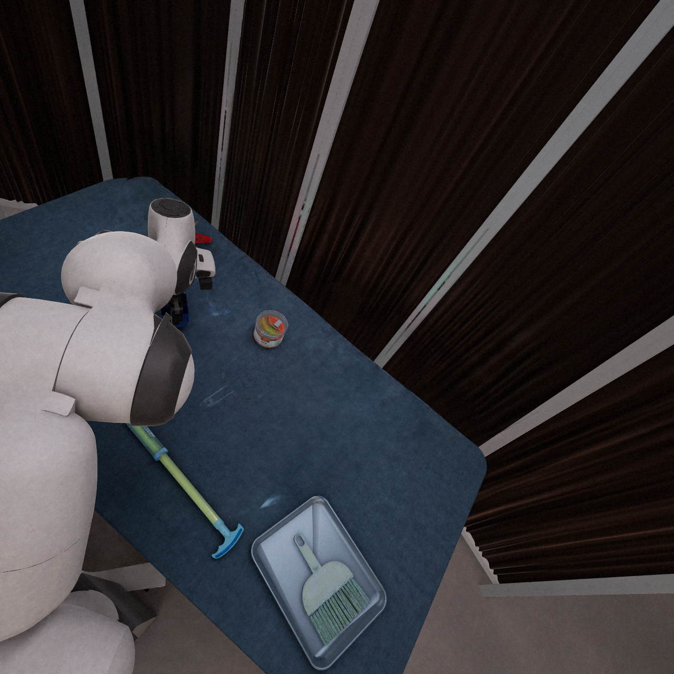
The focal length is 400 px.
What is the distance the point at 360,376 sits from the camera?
3.778 ft

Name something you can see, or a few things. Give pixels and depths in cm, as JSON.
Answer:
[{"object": "hand brush", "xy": [318, 583], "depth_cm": 82.7}]

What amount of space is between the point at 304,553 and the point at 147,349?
2.164ft

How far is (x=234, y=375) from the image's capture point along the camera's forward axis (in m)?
1.031

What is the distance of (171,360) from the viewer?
1.274 feet

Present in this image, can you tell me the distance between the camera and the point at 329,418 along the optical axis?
104.8cm

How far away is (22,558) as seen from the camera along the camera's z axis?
31.5 centimetres

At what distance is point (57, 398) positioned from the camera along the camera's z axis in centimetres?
34.6

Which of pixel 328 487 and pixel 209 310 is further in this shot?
pixel 209 310

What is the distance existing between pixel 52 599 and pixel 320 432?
698 mm

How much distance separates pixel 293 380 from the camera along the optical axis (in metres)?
1.076

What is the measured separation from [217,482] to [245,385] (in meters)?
0.247

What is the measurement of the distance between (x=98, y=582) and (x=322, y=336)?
30.23 inches

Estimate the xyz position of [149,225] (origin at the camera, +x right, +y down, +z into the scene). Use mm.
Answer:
(-353, -211, 746)

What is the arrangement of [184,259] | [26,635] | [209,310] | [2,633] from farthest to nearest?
[209,310] > [184,259] > [26,635] > [2,633]

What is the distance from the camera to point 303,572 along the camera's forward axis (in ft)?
2.750

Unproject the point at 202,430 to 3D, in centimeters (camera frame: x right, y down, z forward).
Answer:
(-31.6, 22.0, 93.1)

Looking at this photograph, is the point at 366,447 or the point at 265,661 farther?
the point at 366,447
